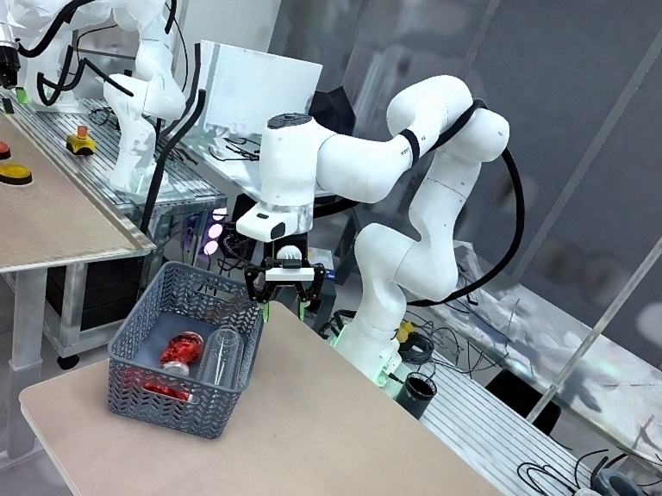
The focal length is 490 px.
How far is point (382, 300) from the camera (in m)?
1.158
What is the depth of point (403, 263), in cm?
110.5
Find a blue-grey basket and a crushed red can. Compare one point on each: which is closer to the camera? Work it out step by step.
Blue-grey basket: at (166, 331), depth ≈ 100.8 cm
Crushed red can: at (178, 350), depth ≈ 91.4 cm
Comparison: 91.4 < 100.8
Answer: crushed red can
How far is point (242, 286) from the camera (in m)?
1.025
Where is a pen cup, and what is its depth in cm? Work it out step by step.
Position in the image: (410, 399)
Edges: (402, 385), (430, 402)
Size in pixels = √((430 − 402)² + (402 − 385)²) = 33 px
Actual size ≈ 7.7 cm
Distance = focal length × actual size ÷ size in pixels = 490 × 7.7 ÷ 33 = 114.3 cm
